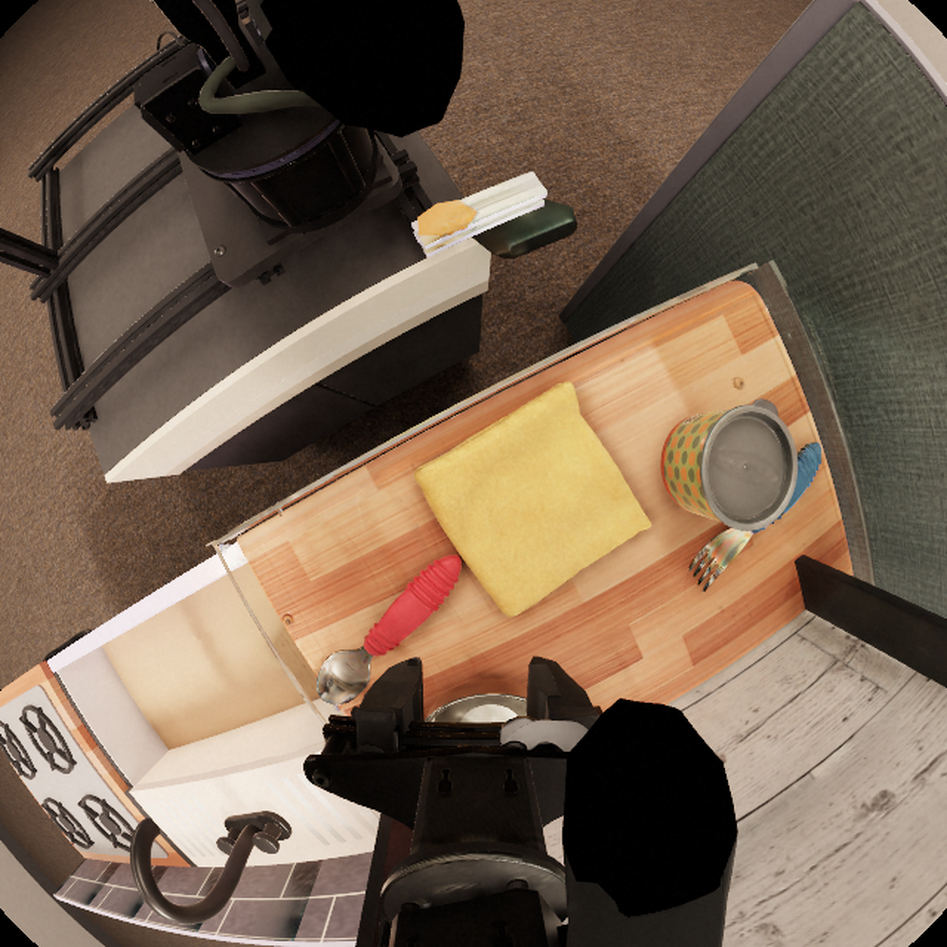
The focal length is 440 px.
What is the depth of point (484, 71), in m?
0.724
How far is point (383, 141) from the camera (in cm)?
26.0
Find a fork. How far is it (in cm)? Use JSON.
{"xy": [716, 551], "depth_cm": 25.6}
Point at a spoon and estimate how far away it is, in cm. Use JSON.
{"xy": [395, 625], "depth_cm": 24.5}
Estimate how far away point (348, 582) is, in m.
0.259
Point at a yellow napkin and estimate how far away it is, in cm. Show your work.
Pixel: (543, 489)
Edges: (456, 548), (610, 455)
Size in the image = √((610 - 456)² + (548 - 455)²) = 180 px
True size ≈ 10.2 cm
Depth = focal length · true size / size in the image = 440 · 10.2 / 180 = 24.9 cm
